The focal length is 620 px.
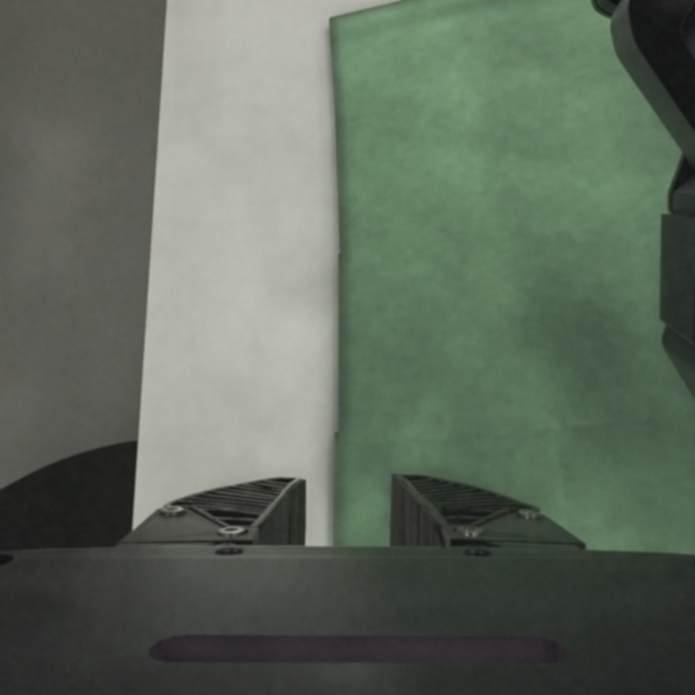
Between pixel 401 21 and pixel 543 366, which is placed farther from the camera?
pixel 401 21

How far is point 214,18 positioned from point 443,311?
0.724 ft

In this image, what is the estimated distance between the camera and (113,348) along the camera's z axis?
118.0 cm

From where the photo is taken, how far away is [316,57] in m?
0.301

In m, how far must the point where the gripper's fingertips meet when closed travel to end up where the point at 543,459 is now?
0.065

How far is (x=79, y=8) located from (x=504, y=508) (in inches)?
76.37

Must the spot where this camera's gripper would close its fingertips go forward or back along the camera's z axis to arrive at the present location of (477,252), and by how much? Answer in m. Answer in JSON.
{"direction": "forward", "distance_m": 0.050}

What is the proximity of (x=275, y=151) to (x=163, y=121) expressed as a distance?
66 millimetres

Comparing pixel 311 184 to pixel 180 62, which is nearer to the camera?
pixel 311 184

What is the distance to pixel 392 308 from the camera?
229mm

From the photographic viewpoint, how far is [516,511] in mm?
142

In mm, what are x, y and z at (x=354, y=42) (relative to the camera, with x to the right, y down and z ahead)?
(3, -144, 292)

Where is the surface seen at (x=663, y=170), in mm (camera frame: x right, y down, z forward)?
(117, -65, 229)

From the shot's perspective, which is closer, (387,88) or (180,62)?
(387,88)

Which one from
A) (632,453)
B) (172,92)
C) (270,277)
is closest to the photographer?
(632,453)

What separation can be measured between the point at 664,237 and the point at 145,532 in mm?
143

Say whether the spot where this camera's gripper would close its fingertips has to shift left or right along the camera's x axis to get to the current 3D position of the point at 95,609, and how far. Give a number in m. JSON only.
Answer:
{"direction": "left", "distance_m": 0.019}

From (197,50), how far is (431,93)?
13.4cm

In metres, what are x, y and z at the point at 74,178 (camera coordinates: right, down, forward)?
(-0.617, -0.381, 1.394)

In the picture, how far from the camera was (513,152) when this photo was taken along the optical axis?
24.6 cm

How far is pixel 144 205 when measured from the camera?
131.5 cm

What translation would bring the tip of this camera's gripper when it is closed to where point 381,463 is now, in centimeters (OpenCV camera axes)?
(1.1, -1.2, 2.5)

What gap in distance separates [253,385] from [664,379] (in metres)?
0.142

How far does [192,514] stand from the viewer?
0.135 m

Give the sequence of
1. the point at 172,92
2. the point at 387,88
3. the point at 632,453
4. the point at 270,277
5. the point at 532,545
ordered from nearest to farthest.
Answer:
the point at 532,545
the point at 632,453
the point at 270,277
the point at 387,88
the point at 172,92

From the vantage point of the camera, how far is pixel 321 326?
0.238 m

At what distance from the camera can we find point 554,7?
274mm
